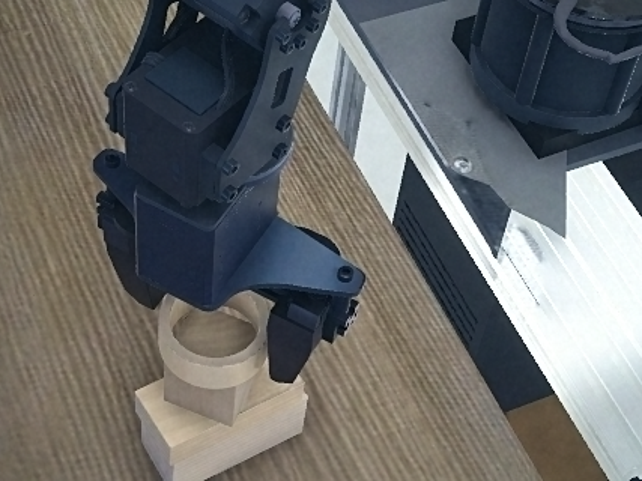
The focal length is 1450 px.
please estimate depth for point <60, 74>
The depth is 0.719 m.

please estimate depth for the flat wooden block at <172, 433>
The depth is 0.554 m.

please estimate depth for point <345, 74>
The depth is 1.130 m.

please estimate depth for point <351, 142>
The depth is 1.200 m.

